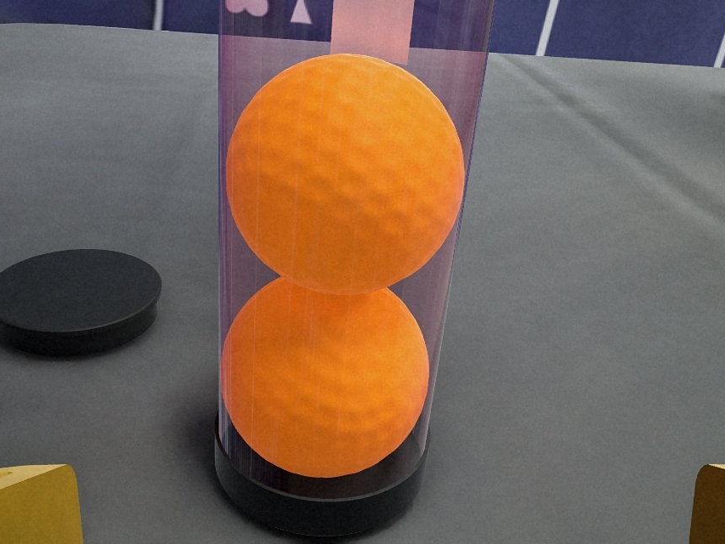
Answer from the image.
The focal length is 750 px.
Query: Which of the spot at pixel (237, 501) and the black round tube cap at (26, 291) is at the greater distance from the camera?
Result: black round tube cap at (26, 291)
Query: Which of the clear plastic tube at (336, 81) and the spot at pixel (281, 505) is at the greater distance from the camera?
Result: spot at pixel (281, 505)
Query: Which of the spot at pixel (98, 269) and the spot at pixel (721, 478) is at the greater distance from the camera?
Result: spot at pixel (98, 269)
Query: Which of the spot at pixel (70, 520) and the spot at pixel (235, 483) is at the greater distance from the camera?
Result: spot at pixel (235, 483)
Query: Tell me the distance from the viewpoint to the spot at pixel (61, 495). Give it in inches. Leave out the unit.
Result: 3.5
